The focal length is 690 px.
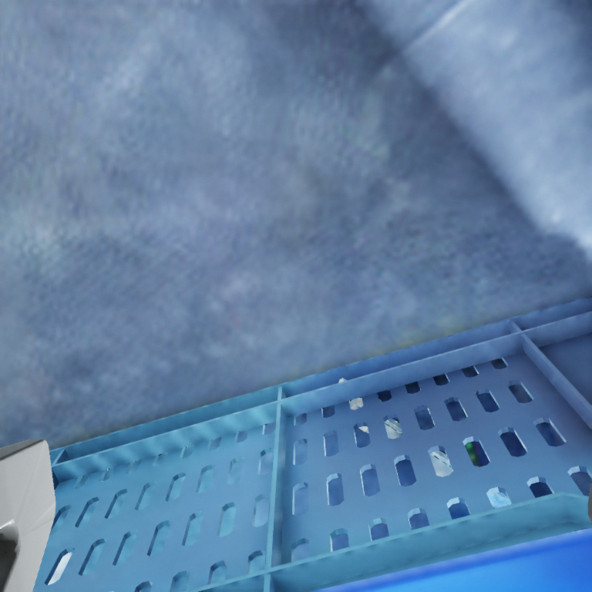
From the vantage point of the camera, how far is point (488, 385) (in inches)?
16.38

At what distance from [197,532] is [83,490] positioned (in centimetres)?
10.2

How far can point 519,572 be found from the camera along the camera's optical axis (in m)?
0.212

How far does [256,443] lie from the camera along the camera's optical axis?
44.0 cm

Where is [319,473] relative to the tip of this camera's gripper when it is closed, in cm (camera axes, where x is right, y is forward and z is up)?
(0.9, 26.6, -6.8)

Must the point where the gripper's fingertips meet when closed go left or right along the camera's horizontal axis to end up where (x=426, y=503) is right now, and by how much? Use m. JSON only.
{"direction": "right", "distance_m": 0.057}

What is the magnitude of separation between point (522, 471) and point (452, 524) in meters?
0.060

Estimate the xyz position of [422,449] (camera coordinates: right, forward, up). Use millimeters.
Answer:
(68, 371, -83)

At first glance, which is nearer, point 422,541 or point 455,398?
point 422,541

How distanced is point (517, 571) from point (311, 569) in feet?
0.345

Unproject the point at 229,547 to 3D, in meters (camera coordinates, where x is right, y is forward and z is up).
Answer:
(-0.033, 0.342, -0.125)

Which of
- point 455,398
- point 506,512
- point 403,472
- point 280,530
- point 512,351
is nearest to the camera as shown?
point 506,512

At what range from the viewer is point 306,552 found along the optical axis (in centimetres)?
52.0

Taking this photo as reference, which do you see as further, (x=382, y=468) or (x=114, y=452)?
(x=114, y=452)

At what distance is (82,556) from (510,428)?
9.51 inches

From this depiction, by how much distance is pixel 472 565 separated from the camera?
0.223 meters

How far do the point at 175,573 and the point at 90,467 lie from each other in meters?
0.161

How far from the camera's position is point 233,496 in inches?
15.26

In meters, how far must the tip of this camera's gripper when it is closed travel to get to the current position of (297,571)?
0.198

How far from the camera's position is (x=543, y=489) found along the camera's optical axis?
0.503 metres

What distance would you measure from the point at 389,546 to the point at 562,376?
149mm

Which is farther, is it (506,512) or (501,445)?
(501,445)

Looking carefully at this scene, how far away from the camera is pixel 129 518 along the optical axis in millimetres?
401

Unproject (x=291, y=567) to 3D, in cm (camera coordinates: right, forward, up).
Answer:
(-0.2, 29.2, -11.5)

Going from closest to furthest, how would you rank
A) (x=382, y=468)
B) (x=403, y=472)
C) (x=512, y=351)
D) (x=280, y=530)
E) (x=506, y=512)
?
(x=506, y=512)
(x=280, y=530)
(x=382, y=468)
(x=512, y=351)
(x=403, y=472)

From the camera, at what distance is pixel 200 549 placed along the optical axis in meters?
0.349
